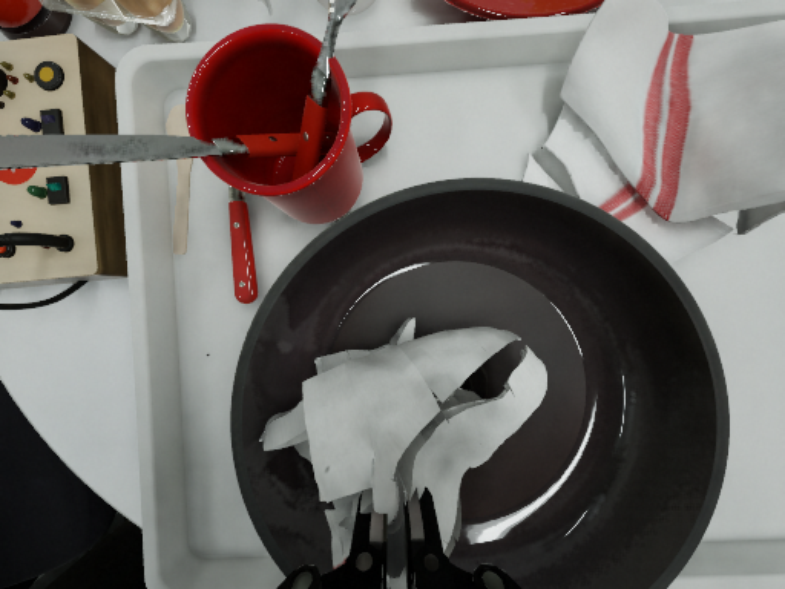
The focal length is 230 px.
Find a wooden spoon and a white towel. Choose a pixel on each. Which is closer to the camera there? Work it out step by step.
Wooden spoon: pixel (184, 169), depth ≈ 20.4 cm
White towel: pixel (379, 444), depth ≈ 11.1 cm
Depths: 11.1 < 20.4
Closer: white towel
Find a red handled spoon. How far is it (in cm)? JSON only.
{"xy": [246, 278], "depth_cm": 19.4}
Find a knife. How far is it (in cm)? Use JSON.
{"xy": [167, 149], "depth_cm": 11.3}
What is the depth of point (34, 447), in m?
0.477
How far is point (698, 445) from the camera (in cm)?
14.9
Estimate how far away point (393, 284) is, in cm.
19.8
